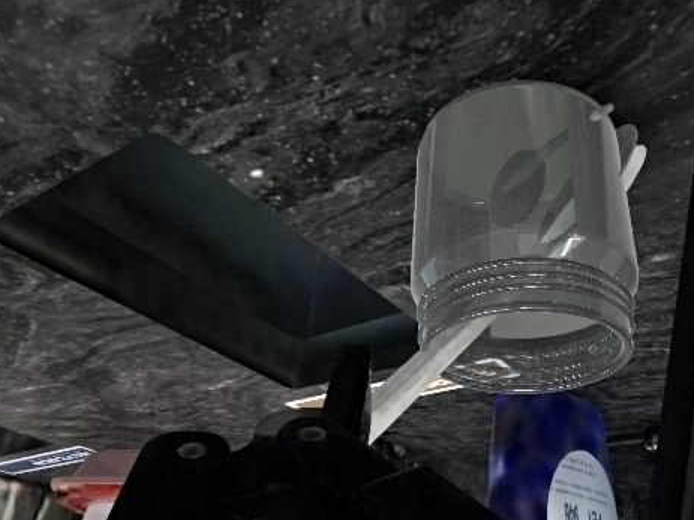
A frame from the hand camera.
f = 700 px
Of the clear jar at <532, 224> and pixel <135, 56>, the one in front from the camera's view is the clear jar at <532, 224>.
Pixel <429, 499> appears at a camera distance of 9.1 cm.
The clear jar at <532, 224> lies at a distance from pixel <463, 17> of about 7.1 cm.
The 3D distance between pixel <203, 265> and pixel <429, 499> comes to 55.6 cm.
Seen from the camera, pixel <463, 17> lies at a depth of 22.1 cm.
The distance of pixel <0, 357> from pixel <406, 185> is about 34.9 cm.
Pixel <406, 185> lies at roughly 29.4 cm from the camera.
Pixel <257, 216> appears at a camera distance of 70.1 cm.
